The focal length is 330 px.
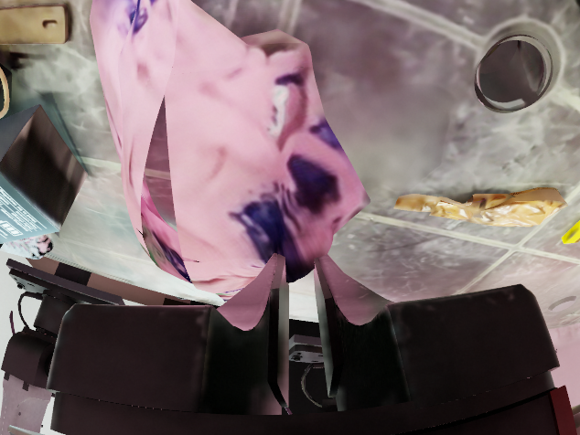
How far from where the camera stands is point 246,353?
52mm

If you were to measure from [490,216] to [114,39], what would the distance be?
0.26 meters

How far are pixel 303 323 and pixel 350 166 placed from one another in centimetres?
78.1

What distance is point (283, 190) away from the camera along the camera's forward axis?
0.13 metres

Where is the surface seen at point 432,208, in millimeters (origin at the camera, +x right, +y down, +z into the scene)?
(99, -6, 214)

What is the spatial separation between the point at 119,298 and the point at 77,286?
2.71 inches

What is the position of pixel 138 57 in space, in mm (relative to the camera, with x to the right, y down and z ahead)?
(-59, -62, 107)

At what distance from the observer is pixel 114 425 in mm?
25

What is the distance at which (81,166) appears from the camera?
0.677ft

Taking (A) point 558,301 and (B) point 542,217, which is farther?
(A) point 558,301

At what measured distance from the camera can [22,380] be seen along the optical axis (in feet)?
0.94

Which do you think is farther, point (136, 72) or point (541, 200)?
point (541, 200)

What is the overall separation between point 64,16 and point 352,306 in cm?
18.6

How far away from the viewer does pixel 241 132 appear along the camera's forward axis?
0.12 metres

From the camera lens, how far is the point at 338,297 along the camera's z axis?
8.6 cm

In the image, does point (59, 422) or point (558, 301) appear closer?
point (59, 422)

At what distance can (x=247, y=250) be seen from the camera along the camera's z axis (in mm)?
137
